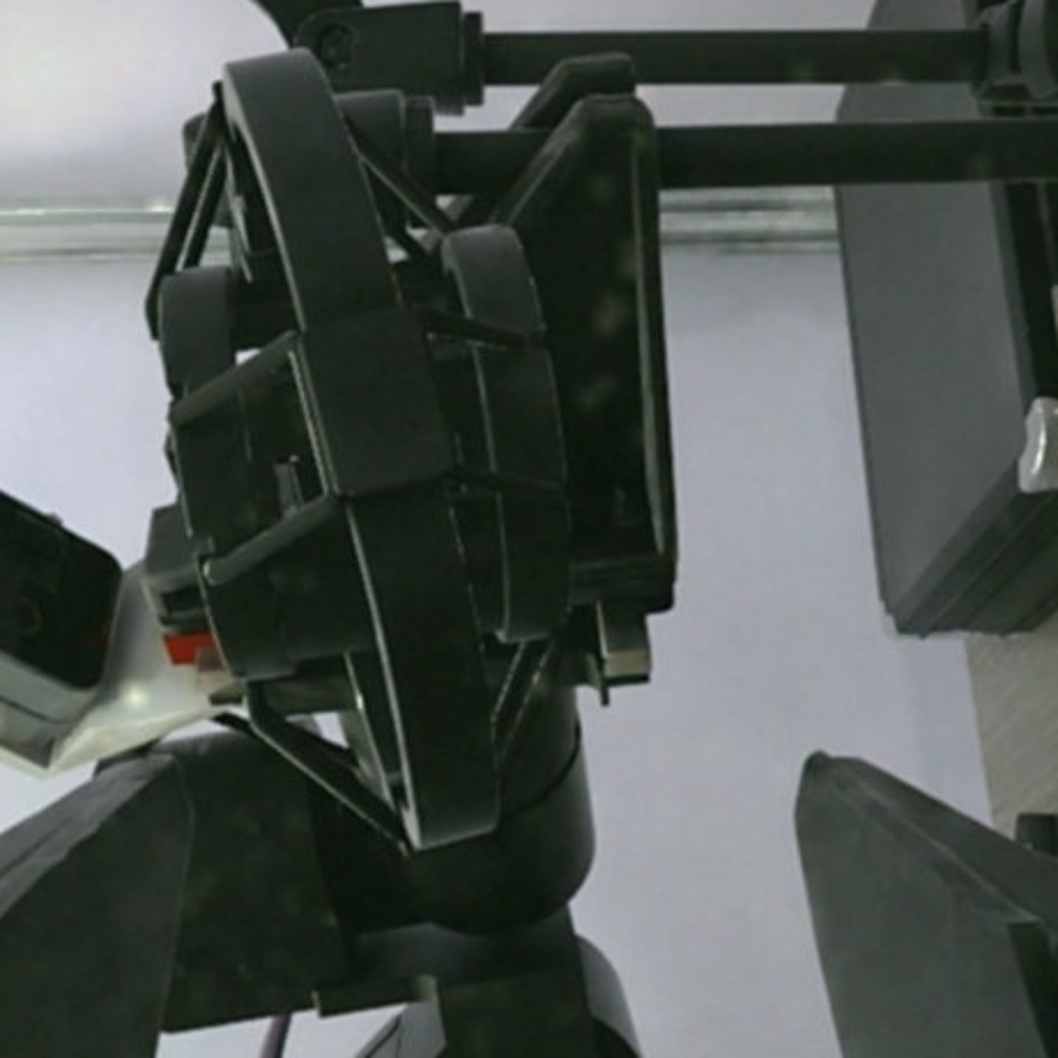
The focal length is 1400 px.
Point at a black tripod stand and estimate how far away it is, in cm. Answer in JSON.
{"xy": [389, 550], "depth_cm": 13.3}
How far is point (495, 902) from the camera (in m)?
0.349
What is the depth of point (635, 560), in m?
0.259
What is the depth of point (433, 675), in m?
0.137
